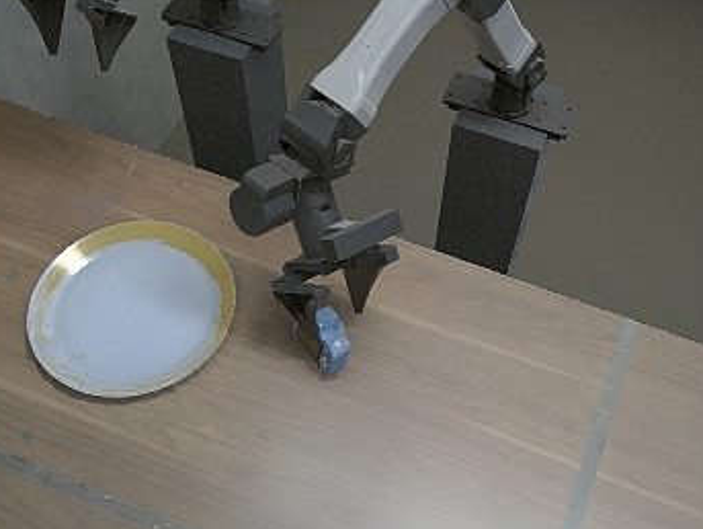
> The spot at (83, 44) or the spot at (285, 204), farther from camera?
the spot at (83, 44)
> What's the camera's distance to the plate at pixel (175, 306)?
approximately 109.4 centimeters
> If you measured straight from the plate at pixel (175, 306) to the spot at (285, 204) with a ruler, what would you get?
approximately 27.0 centimeters
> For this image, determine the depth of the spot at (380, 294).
approximately 110.7 centimeters
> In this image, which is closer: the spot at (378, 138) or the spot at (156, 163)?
the spot at (156, 163)
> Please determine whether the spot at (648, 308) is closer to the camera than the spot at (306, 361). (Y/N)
N
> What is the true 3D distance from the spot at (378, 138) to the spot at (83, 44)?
approximately 86.9 centimeters
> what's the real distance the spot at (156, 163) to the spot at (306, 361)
approximately 39.7 centimeters
